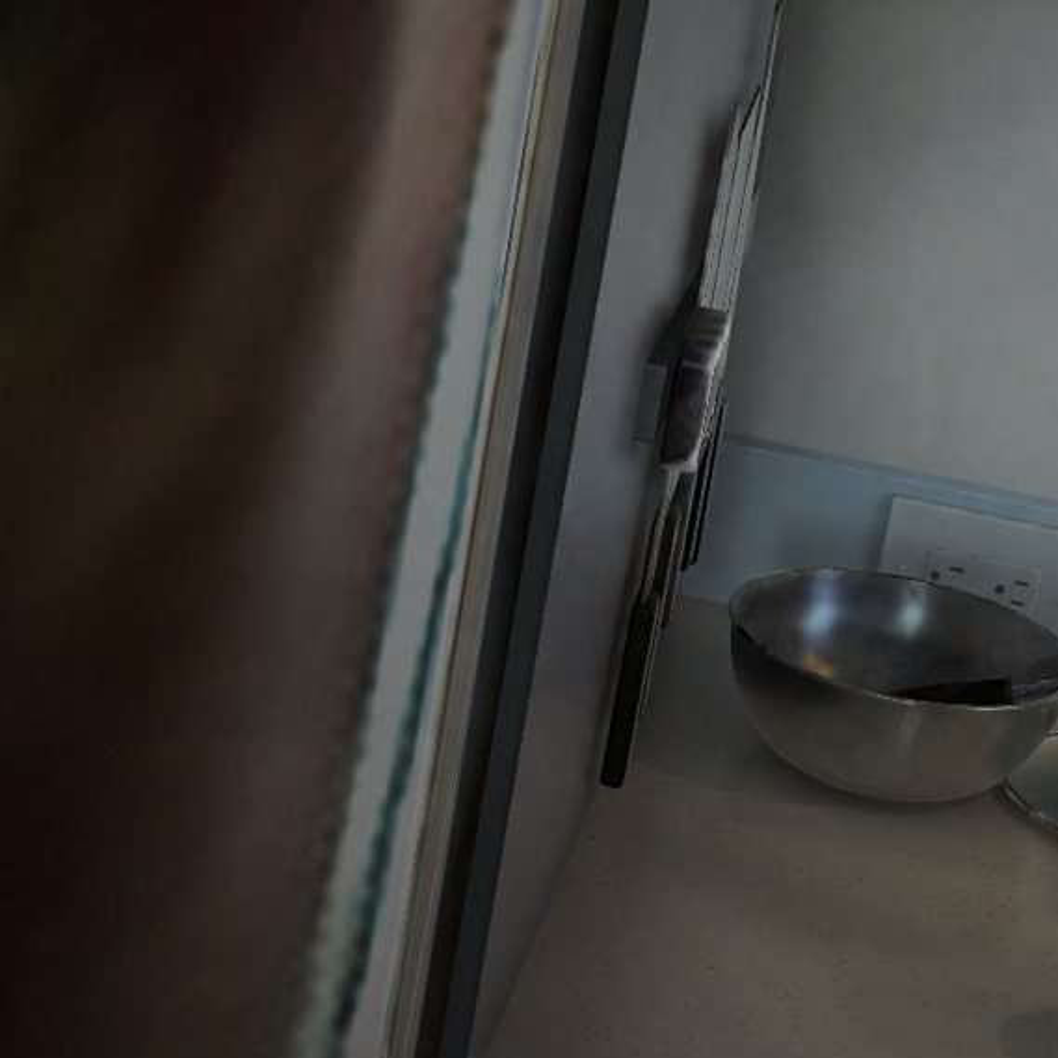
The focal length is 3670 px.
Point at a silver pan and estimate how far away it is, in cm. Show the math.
Position in the image: (830, 681)
Opposite edges: (731, 654), (1055, 719)
Span in pixels = √((1055 − 731)² + (719 − 654)²) = 330 px
True span ≈ 17.6 cm
Depth = focal length × true span / span in pixels = 3670 × 17.6 / 330 = 195.7 cm
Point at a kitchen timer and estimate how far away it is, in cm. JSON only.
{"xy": [711, 344], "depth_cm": 168.5}
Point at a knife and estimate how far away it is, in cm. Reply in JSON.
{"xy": [612, 763], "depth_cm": 182.9}
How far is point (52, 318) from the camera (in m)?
1.29
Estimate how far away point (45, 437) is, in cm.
130.1
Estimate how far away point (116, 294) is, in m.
1.28
